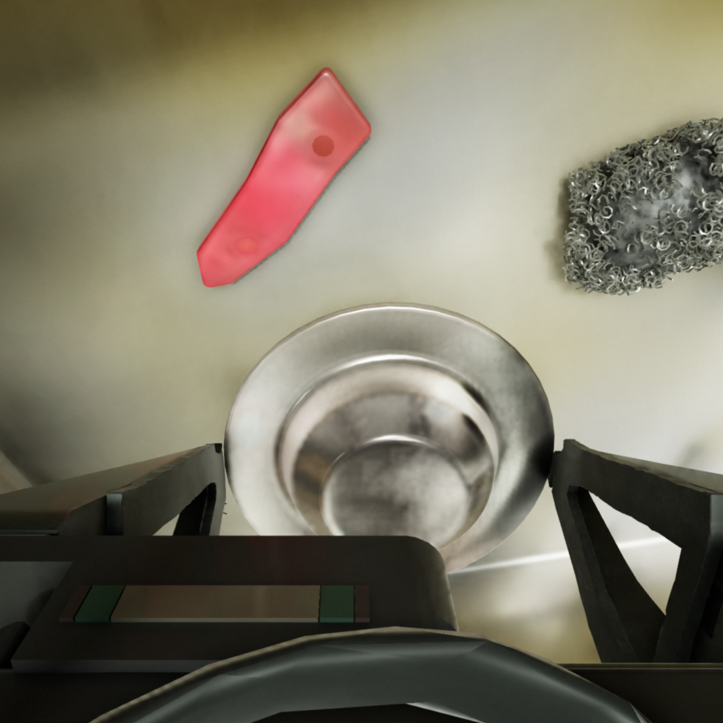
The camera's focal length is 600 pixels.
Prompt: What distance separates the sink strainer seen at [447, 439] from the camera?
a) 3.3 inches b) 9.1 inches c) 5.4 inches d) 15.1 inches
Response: c) 5.4 inches

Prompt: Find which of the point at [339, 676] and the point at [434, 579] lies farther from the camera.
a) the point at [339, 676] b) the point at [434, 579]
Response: b) the point at [434, 579]

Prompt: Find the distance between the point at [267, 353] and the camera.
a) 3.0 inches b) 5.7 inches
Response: b) 5.7 inches

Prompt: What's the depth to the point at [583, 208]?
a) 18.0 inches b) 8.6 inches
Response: b) 8.6 inches

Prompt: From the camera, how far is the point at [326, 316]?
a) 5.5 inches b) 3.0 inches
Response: a) 5.5 inches

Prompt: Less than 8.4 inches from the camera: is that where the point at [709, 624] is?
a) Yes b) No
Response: a) Yes

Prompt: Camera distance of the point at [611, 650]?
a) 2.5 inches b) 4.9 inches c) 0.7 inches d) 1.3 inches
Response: b) 4.9 inches

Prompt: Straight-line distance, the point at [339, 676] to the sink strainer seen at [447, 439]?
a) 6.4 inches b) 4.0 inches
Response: b) 4.0 inches

